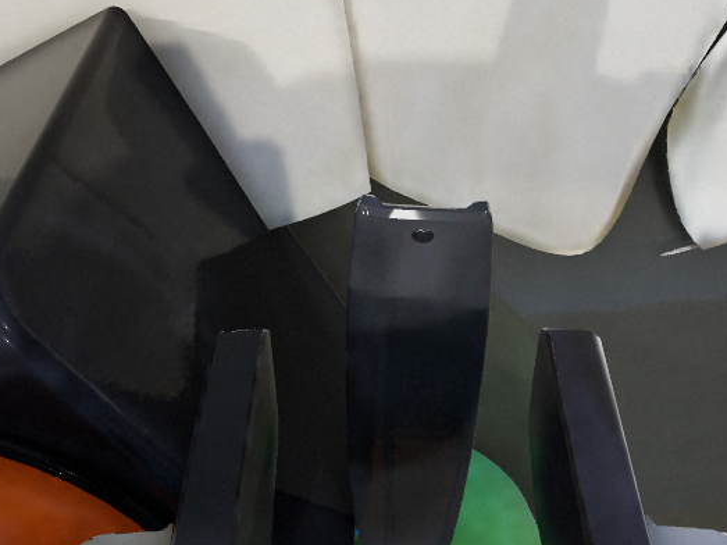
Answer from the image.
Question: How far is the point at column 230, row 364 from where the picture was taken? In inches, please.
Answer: 4.4 inches.

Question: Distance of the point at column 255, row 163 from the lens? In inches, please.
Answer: 7.3 inches.

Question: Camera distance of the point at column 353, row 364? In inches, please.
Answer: 5.5 inches.

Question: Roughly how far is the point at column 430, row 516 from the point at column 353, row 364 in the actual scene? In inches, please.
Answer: 2.0 inches.

